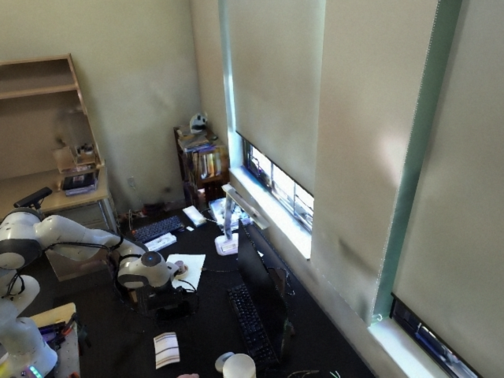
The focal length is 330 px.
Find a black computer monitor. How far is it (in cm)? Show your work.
Location: (271, 319)
Edge pixels: (238, 219), (290, 337)
Apparent size = sqrt((290 - 238)**2 + (337 - 219)**2) = 129 px
Real size ~ 54.7 cm
Distance from the camera = focal length * real size / apparent size = 330 * 54.7 / 129 = 139.9 cm
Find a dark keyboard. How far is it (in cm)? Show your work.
Location: (146, 231)
Edge pixels: (134, 238), (181, 221)
Apparent size = sqrt((181 - 134)**2 + (238 - 221)**2) = 50 px
Real size ~ 31.1 cm
Distance from the camera = focal length * real size / apparent size = 330 * 31.1 / 50 = 205.3 cm
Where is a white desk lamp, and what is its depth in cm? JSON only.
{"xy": [256, 217], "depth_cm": 165.9}
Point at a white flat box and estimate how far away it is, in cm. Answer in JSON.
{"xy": [168, 237], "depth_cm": 208.5}
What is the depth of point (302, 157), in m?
1.767
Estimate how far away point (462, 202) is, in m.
0.954
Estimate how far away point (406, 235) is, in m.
1.186
